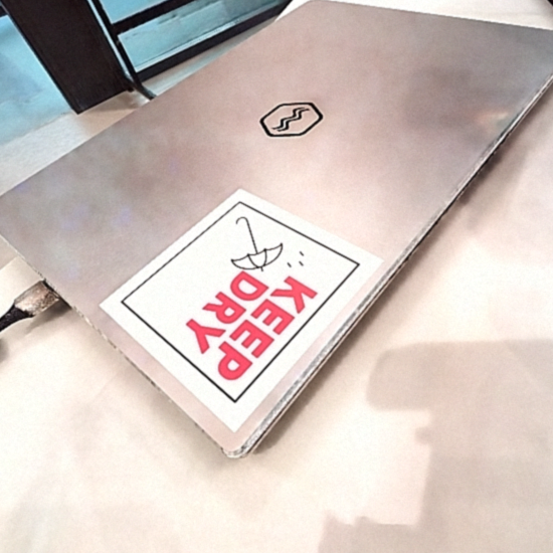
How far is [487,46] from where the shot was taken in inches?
9.56

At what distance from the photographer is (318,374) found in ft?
0.50

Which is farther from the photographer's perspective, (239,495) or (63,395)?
(63,395)

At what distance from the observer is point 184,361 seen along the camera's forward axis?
144 mm

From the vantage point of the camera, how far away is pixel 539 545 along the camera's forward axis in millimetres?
101

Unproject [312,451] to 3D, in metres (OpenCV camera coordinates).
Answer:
(0.014, 0.066, 0.134)

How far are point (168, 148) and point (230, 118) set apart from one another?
0.145 feet

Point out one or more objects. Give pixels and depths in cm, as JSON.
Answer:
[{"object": "silver laptop", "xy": [199, 260], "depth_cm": 17.6}]

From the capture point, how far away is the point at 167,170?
22.6cm

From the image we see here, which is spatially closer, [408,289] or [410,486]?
[410,486]

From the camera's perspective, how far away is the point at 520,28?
249mm

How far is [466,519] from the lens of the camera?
0.11m

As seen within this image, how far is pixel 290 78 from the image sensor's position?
26.6 centimetres

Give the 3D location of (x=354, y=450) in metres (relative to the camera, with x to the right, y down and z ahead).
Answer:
(0.029, 0.065, 0.130)

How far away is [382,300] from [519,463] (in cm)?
8.1

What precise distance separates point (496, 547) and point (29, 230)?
0.836ft

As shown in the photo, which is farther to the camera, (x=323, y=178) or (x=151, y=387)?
(x=323, y=178)
